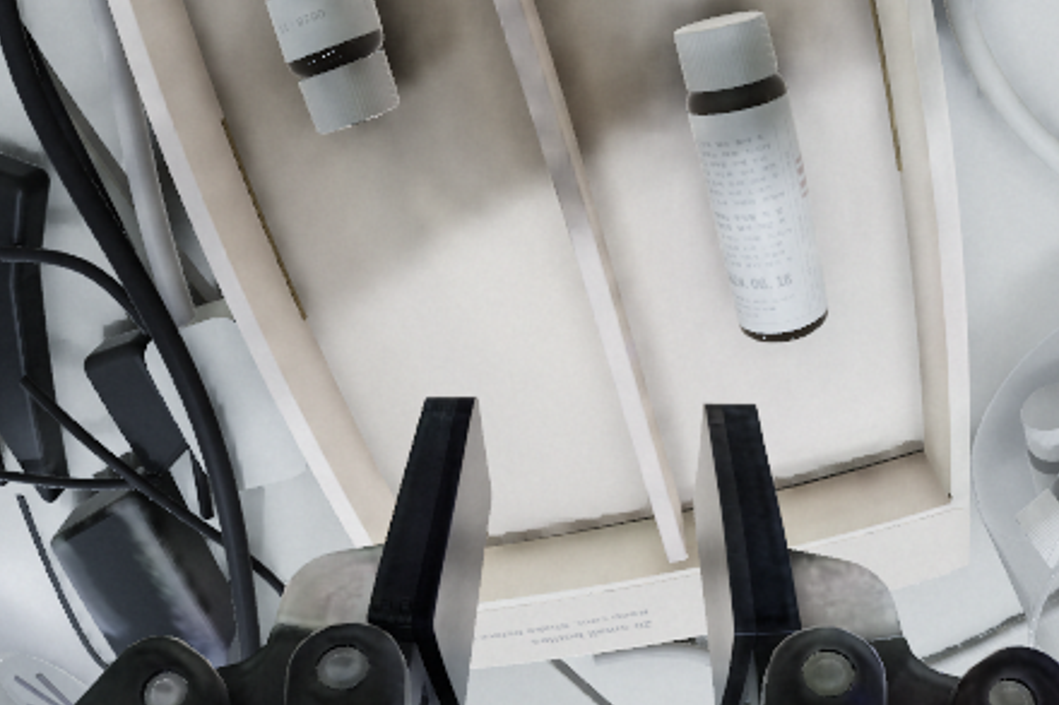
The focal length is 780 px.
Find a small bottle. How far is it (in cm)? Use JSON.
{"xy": [744, 215], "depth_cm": 17.5}
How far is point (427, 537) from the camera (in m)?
0.083
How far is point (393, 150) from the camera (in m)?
0.192
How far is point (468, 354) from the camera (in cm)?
21.7
